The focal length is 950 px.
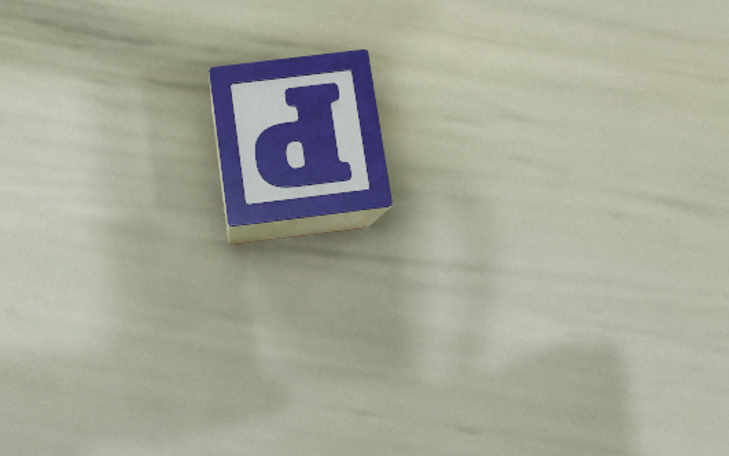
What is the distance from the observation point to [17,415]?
18.3 cm

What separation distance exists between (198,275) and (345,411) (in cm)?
4.0

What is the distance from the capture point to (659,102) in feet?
0.687

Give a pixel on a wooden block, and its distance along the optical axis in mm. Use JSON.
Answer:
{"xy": [298, 117], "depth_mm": 167}

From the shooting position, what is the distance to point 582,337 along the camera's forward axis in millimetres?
201

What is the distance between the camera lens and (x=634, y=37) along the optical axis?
211mm

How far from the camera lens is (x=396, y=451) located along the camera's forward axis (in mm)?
193

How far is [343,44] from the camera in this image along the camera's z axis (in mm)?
202

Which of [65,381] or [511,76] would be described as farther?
[511,76]

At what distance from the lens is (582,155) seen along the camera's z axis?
206mm

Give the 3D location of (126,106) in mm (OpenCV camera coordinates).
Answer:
(-50, -25, 193)

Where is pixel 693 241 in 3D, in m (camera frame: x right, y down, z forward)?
(0.067, 0.002, 0.207)

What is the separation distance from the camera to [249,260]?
0.193m

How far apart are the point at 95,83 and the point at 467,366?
0.096 m

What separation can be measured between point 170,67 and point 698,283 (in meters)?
0.118

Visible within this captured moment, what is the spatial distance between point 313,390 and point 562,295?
0.054 meters
